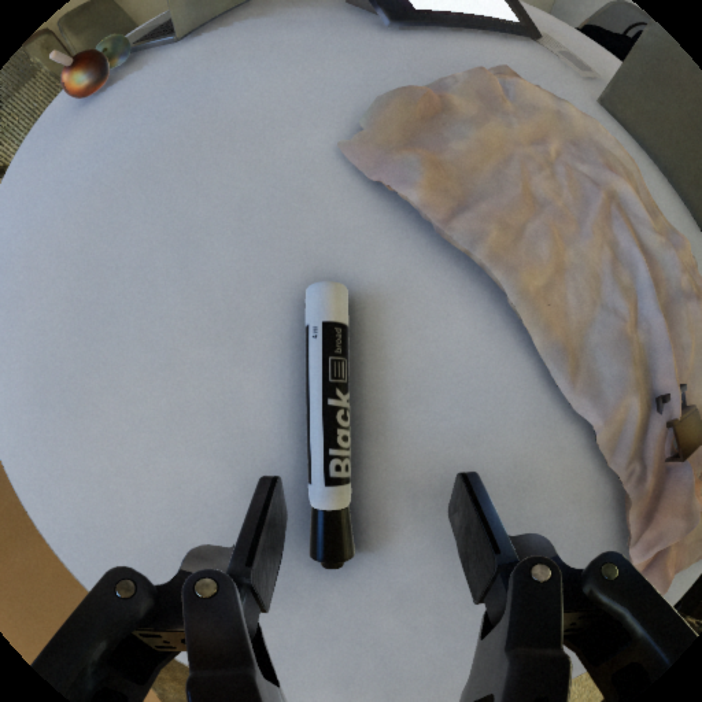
Query: how far away is pixel [165, 154] from the camera in this shot
(in cm)
Result: 16.5 cm
Query: Compute the norm of the vector from the peach towel located at [512, 170] to the metal bracket located at [687, 424]. (in cm)
Result: 20.1 cm
Query: From the camera, how far is pixel [568, 462] in cm?
Result: 12.8 cm
Query: Which one is deeper in the image, the peach towel located at [512, 170] or the marker located at [325, 329]?
Result: The peach towel
